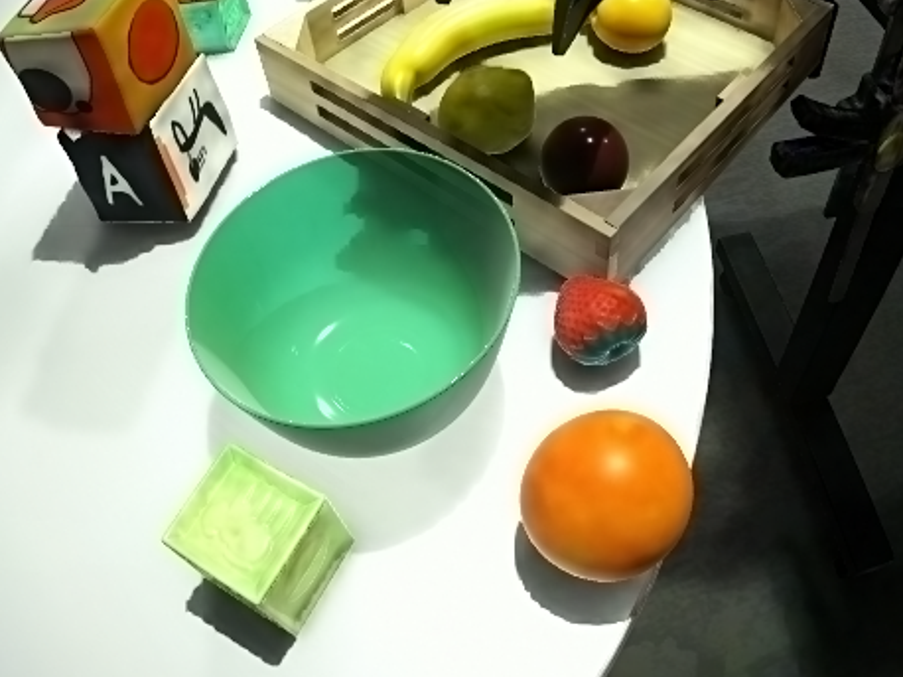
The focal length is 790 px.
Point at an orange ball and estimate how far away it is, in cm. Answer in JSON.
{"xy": [584, 512], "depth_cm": 28.4}
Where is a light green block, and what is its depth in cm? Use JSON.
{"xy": [267, 555], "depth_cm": 28.3}
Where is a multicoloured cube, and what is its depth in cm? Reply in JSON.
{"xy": [121, 48], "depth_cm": 36.1}
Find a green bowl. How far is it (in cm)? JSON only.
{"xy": [407, 245], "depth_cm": 41.0}
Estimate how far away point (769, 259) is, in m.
1.39
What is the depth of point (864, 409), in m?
1.20
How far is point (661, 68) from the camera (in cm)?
55.0
